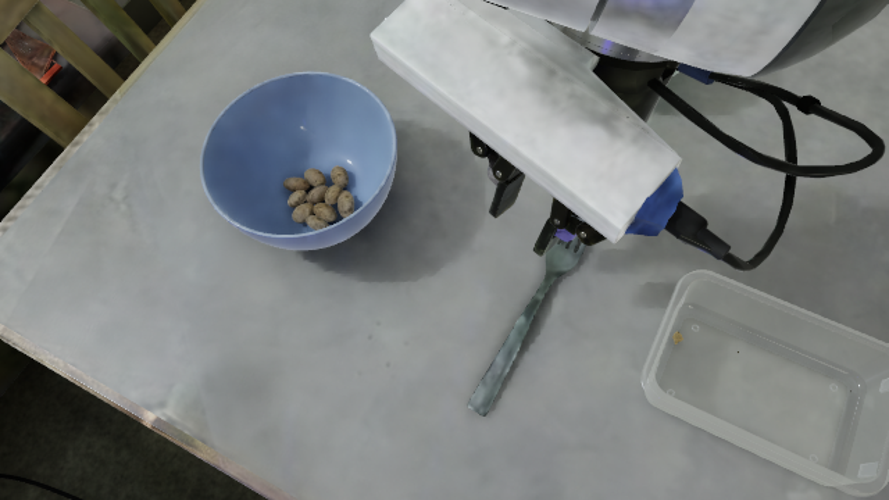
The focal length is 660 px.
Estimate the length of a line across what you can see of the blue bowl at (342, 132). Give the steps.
Physical size ≈ 15.0 cm
Opposite edges: (200, 161), (395, 161)
Size in the image = 395 - 200 = 195 px
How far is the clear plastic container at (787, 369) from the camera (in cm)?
45.2
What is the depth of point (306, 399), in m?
0.493
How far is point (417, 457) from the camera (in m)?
0.470
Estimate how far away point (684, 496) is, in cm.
44.9
